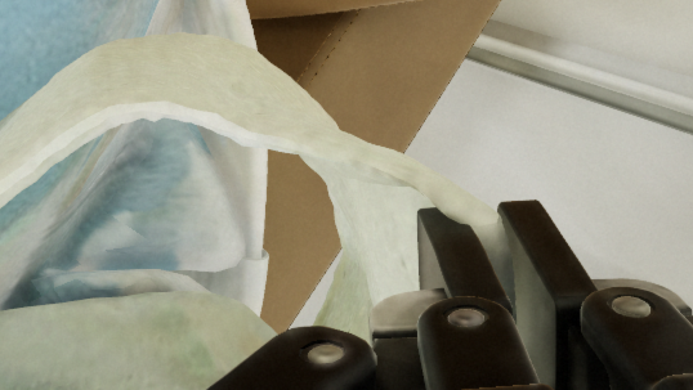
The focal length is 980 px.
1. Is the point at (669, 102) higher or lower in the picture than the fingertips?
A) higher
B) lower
A
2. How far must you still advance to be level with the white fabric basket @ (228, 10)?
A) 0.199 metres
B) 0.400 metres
A
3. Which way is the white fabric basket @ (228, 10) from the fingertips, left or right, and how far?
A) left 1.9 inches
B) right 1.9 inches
A
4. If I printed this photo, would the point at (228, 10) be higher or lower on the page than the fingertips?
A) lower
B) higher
B
